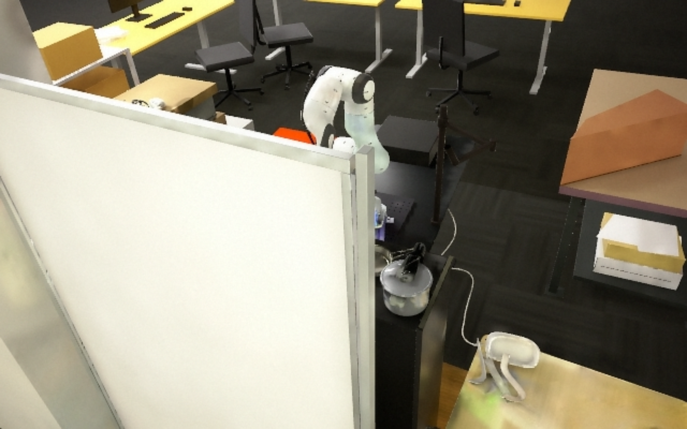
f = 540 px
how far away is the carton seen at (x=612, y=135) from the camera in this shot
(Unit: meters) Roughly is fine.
2.5 metres
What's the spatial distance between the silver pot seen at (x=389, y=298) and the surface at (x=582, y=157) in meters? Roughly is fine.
1.6 metres
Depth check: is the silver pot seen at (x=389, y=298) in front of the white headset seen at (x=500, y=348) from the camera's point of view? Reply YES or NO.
YES
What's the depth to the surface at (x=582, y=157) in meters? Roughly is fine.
2.5 metres
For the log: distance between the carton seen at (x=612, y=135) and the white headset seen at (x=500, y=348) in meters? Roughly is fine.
1.3 metres
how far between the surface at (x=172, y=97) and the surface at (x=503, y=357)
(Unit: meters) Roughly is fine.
1.7 metres
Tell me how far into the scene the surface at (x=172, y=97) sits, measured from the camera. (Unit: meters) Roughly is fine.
2.3 metres
